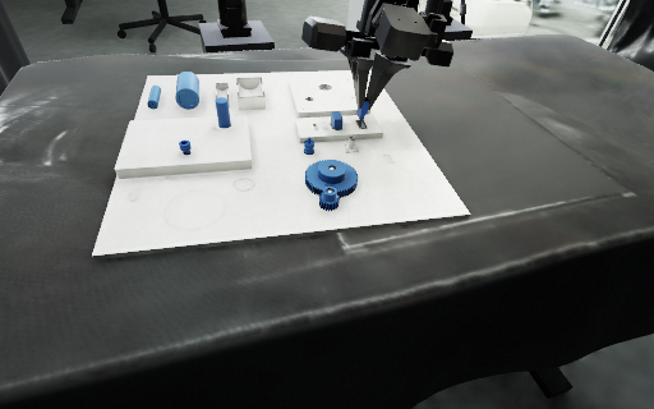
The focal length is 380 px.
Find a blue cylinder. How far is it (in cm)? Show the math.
Pixel: (224, 114)
Edge pixels: (221, 97), (225, 128)
Apparent size = sqrt((225 - 221)^2 + (128 - 97)^2) = 31 px
Actual size ≈ 4.0 cm
Distance = focal length * actual size / apparent size = 380 * 4.0 / 31 = 49.0 cm
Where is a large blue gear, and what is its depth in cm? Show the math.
Pixel: (340, 182)
Edge pixels: (305, 176), (357, 180)
Apparent size = sqrt((357 - 305)^2 + (180 - 176)^2) = 52 px
Actual size ≈ 6.0 cm
Distance = focal length * actual size / apparent size = 380 * 6.0 / 52 = 43.8 cm
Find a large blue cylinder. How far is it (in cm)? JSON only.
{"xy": [189, 97], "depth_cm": 53.6}
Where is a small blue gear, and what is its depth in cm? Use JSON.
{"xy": [331, 202], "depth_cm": 40.3}
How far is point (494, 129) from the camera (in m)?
0.571
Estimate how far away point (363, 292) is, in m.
0.341
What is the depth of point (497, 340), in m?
0.488
